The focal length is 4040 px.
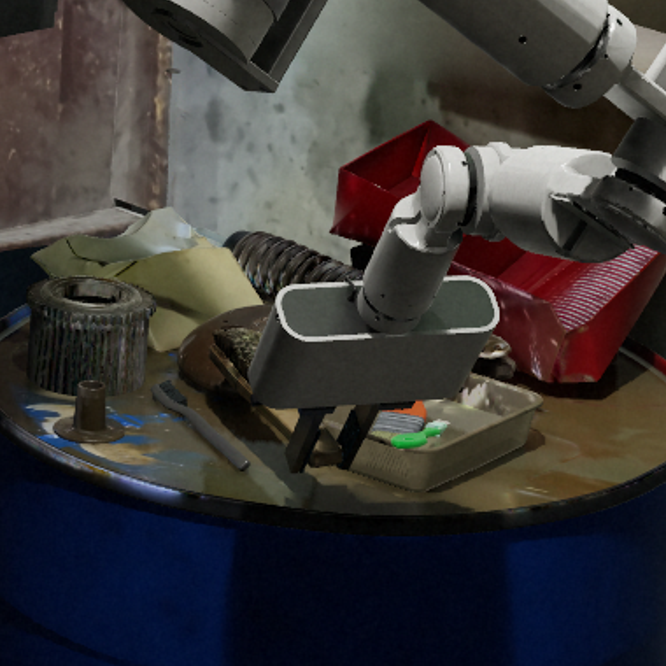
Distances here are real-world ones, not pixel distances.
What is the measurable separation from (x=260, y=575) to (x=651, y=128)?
25.52 inches

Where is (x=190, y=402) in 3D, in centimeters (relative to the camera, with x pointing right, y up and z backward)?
(-11.2, -5.4, -316.2)

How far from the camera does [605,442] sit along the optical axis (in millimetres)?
3145

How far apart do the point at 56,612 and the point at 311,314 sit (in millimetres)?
398

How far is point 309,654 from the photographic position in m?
2.979

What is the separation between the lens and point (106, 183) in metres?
3.600

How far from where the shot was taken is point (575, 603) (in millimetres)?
3038

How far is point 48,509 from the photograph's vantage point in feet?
9.982

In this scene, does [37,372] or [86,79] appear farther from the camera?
[86,79]

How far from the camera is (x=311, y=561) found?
2.954 meters

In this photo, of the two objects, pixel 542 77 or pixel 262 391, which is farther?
pixel 262 391

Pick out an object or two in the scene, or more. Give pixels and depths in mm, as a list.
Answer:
- small flanged hub (106,428): 3082 mm

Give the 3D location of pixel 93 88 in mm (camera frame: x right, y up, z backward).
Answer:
(-211, 215, -3556)

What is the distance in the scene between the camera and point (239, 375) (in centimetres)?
307.2

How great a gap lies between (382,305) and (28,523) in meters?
0.427

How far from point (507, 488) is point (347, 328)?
29.8cm

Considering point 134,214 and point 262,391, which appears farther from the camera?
point 134,214

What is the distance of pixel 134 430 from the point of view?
3095mm
